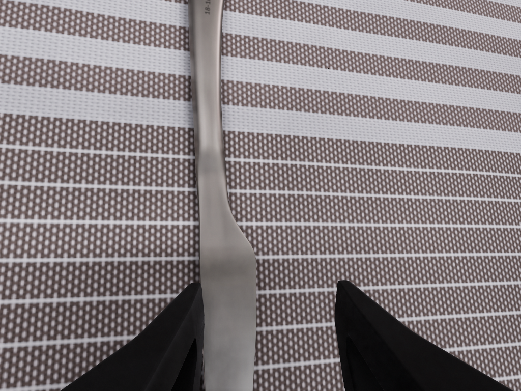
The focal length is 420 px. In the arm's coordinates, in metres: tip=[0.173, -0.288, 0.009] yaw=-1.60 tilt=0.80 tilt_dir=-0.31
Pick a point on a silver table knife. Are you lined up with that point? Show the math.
Silver table knife: at (229, 297)
Spot straight below the gripper: (241, 302)
Gap right in the picture ≈ -0.004 m
Gap up in the picture ≈ 0.002 m
Picture right, in the arm's axes = (cos(yaw), sin(yaw)) = (cos(-1.60), sin(-1.60)) = (-0.029, -1.000)
Picture up, in the arm's axes = (-sin(yaw), cos(yaw)) = (1.000, -0.029)
Move = gap right × picture right + gap up × picture up = -0.004 × (-0.029, -1.000) + 0.002 × (1.000, -0.029) = (0.002, 0.004) m
Target = tip + move = (0.173, -0.288) + (0.002, 0.004) = (0.175, -0.284) m
Distance to move = √(0.002² + 0.004²) = 0.004 m
Lined up (within 0.02 m)? 0.004 < 0.02, so yes
